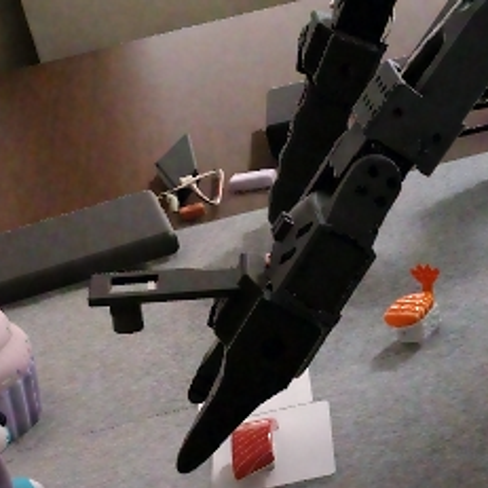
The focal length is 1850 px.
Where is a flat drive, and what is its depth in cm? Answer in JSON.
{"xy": [11, 273], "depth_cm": 122.4}
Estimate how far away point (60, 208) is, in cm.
140.0
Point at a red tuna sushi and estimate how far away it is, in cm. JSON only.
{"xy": [256, 434], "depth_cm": 91.5}
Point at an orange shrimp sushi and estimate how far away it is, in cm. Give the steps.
Location: (415, 328)
Edges: (399, 341), (439, 272)
Apparent size = sqrt((439 - 399)**2 + (341 - 272)**2) = 80 px
True size ~ 4.6 cm
Distance = focal length * true size / apparent size = 1850 * 4.6 / 80 = 106.4 cm
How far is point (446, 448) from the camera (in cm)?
90.8
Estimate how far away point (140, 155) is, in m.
1.482
